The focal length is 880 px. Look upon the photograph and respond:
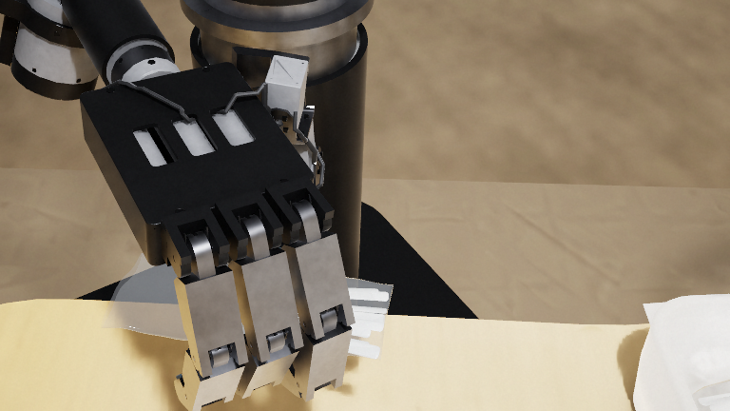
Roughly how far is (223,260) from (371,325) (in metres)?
0.161

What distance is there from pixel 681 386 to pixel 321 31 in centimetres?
37.1

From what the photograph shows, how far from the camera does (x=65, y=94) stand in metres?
0.685

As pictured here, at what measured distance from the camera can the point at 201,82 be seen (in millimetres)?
555

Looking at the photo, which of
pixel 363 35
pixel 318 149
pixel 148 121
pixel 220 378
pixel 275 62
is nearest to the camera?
pixel 220 378

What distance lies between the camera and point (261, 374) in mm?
510

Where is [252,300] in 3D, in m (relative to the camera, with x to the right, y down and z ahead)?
(-0.061, 0.051, 0.472)

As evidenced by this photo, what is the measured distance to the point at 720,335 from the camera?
0.662 metres

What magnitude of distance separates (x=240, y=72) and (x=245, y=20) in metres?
0.129

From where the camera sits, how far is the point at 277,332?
490 mm

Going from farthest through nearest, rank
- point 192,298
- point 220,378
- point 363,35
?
1. point 363,35
2. point 220,378
3. point 192,298

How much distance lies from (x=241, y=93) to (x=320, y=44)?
0.622ft

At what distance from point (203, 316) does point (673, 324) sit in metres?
0.364

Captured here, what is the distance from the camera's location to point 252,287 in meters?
0.471

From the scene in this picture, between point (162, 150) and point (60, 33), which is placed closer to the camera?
point (162, 150)

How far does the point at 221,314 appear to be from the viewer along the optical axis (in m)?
0.466

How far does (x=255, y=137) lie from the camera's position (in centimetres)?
52.4

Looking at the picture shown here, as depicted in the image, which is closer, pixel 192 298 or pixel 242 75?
pixel 192 298

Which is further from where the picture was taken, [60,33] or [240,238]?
[60,33]

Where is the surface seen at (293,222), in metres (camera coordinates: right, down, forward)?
(-0.039, 0.009, 0.473)

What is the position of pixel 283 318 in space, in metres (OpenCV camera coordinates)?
(-0.045, 0.062, 0.484)

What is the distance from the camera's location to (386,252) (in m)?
1.327

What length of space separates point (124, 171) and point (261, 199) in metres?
0.079
